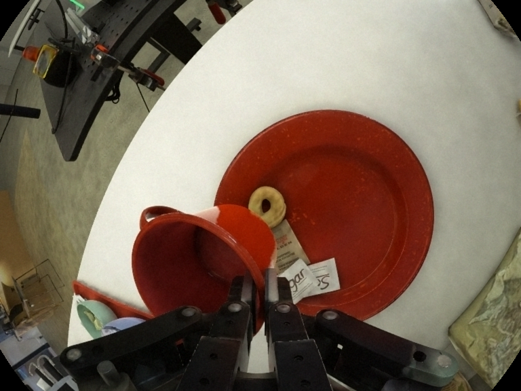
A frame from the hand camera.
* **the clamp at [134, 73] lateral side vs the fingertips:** left
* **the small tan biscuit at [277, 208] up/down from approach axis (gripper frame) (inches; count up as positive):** +1
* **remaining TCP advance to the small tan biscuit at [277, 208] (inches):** 4
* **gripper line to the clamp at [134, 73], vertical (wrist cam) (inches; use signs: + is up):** +9
